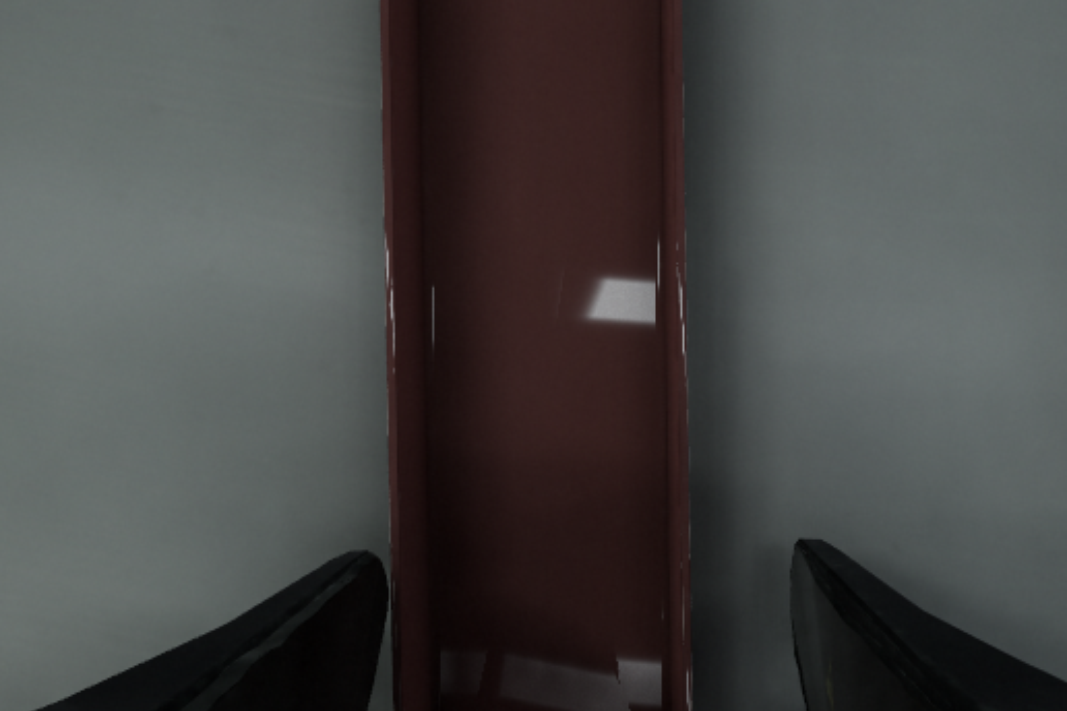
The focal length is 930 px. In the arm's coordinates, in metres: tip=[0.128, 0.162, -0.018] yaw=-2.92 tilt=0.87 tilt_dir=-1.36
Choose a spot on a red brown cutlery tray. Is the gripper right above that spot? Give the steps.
Red brown cutlery tray: pixel (538, 563)
Where the gripper would land: (586, 522)
Offset right in the picture ≈ -0.009 m
Offset up in the picture ≈ -0.006 m
Picture right, in the arm's axes = (cos(yaw), sin(yaw)) = (cos(-2.92), sin(-2.92)) = (-0.976, -0.220)
Picture up, in the arm's axes = (-sin(yaw), cos(yaw)) = (0.220, -0.976)
Move = offset right * picture right + offset up * picture up = -0.009 * (-0.976, -0.220) + (-0.006) * (0.220, -0.976) = (0.007, 0.008) m
Goal = tip + move = (0.128, 0.162) + (0.007, 0.008) = (0.135, 0.170) m
Length of the move = sqrt(0.007^2 + 0.008^2) = 0.011 m
Lined up (within 0.02 m)? 0.011 < 0.02, so yes
